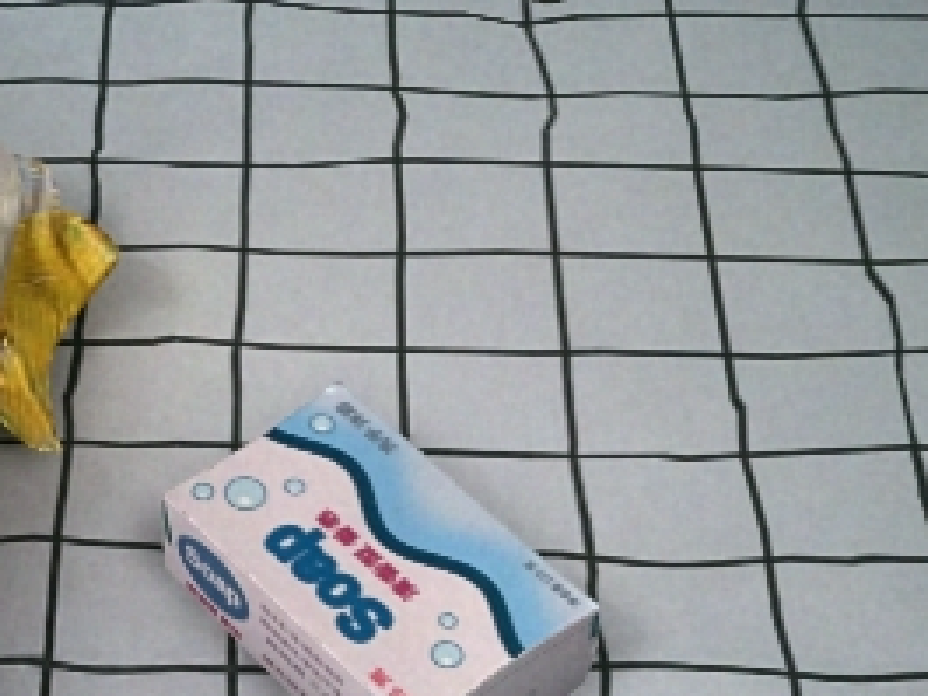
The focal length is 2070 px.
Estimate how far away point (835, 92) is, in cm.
67.6
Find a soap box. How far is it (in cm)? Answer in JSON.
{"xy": [432, 666], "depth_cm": 49.5}
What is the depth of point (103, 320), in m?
0.61
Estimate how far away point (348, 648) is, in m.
0.50
